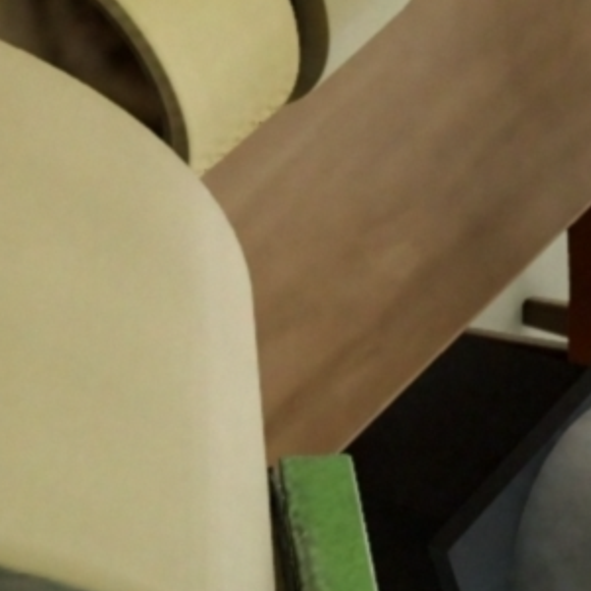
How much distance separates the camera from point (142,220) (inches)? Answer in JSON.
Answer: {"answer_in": 5}
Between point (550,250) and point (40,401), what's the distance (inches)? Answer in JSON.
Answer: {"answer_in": 77}
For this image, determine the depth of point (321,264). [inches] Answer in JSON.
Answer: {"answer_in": 24}
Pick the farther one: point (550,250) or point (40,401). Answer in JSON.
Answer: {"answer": "point (550,250)"}
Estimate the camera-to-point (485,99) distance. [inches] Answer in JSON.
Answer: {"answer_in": 26}
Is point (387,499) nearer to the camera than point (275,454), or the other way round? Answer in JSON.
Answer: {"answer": "point (275,454)"}
